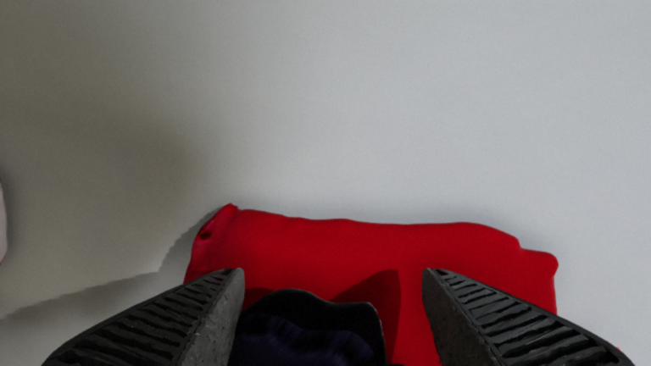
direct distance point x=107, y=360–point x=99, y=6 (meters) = 0.09
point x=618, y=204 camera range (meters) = 0.15
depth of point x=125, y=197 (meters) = 0.15
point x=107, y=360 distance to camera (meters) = 0.08
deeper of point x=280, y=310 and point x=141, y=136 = point x=141, y=136
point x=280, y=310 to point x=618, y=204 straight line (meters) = 0.13
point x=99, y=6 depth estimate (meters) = 0.11
